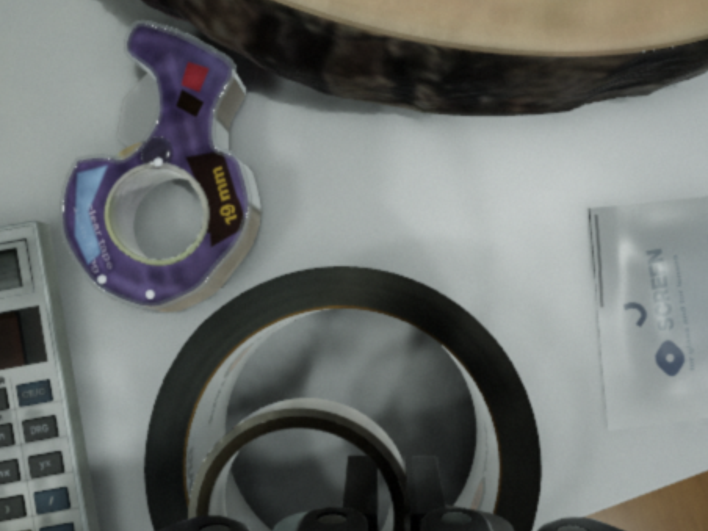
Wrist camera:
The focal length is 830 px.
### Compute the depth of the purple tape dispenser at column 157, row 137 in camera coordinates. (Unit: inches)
9.3 in.

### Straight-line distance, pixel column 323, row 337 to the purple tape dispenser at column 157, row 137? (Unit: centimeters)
Straight line: 7.7 cm.

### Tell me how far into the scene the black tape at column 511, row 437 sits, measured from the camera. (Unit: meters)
0.204 m, roughly.

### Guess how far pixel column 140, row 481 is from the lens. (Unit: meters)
I'd estimate 0.258 m.

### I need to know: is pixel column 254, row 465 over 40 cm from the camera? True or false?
false

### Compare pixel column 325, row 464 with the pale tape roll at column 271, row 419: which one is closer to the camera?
The pale tape roll at column 271, row 419, it seems.

